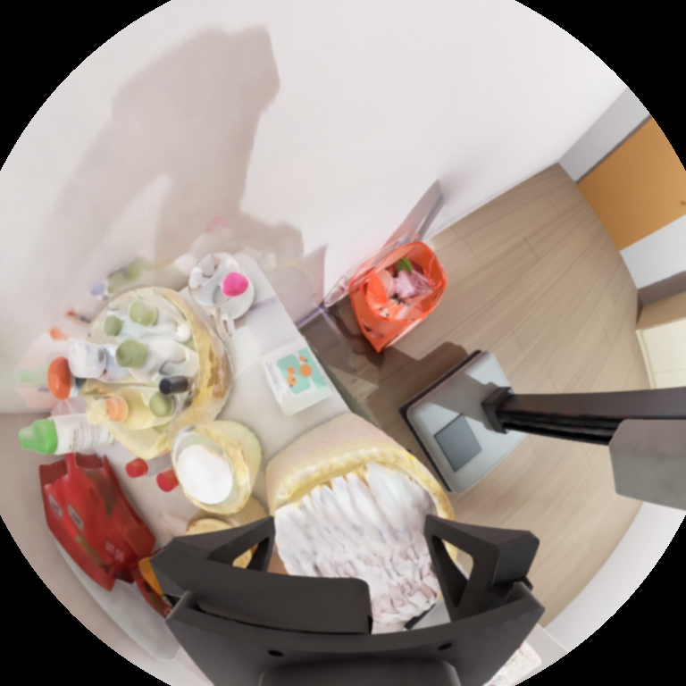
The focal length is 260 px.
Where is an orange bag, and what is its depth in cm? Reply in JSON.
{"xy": [375, 321], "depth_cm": 97.9}
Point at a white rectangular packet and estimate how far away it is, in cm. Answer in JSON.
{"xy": [295, 395], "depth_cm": 26.9}
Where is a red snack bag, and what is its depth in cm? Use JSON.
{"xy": [87, 490], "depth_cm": 20.4}
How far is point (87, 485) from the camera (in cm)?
21.2
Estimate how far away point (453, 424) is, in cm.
93.8
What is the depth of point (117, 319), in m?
0.20
